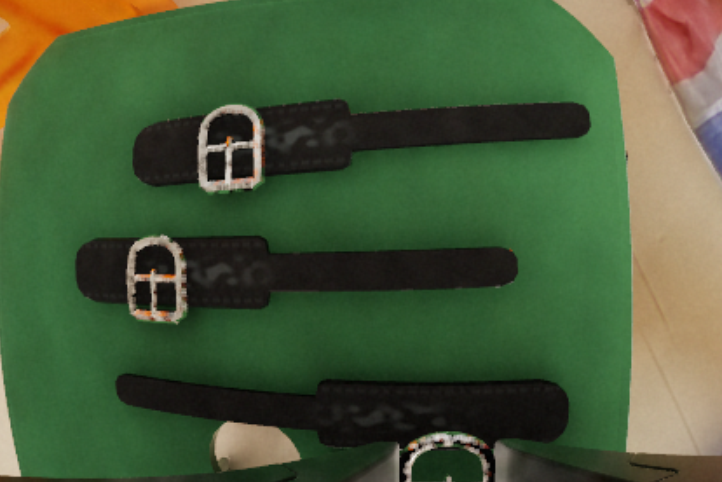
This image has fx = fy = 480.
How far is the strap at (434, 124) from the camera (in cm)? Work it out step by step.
Physical span ≈ 8.4 cm
Edge pixels: (265, 141), (587, 109)
Span in pixels = √((587 − 265)² + (141 − 109)²) = 324 px
Depth = focal length × physical span ÷ span in pixels = 480 × 8.4 ÷ 324 = 12.4 cm
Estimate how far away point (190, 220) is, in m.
0.120
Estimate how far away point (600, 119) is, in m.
0.121
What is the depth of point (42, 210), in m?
0.121
